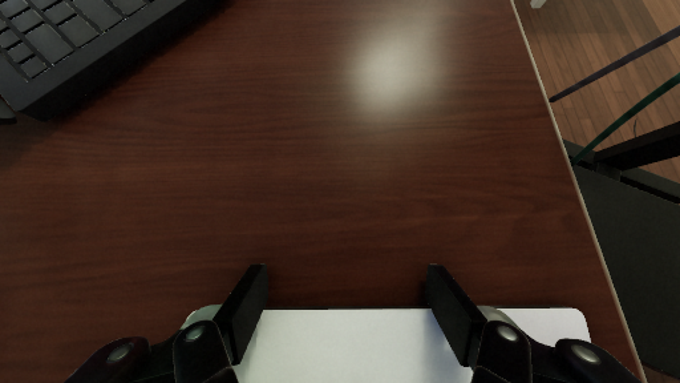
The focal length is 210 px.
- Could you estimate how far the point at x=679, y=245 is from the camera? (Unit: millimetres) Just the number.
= 647
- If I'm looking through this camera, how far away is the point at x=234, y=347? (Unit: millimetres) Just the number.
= 79
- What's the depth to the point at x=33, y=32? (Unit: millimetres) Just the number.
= 143
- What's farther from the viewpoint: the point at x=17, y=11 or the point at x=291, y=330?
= point at x=17, y=11
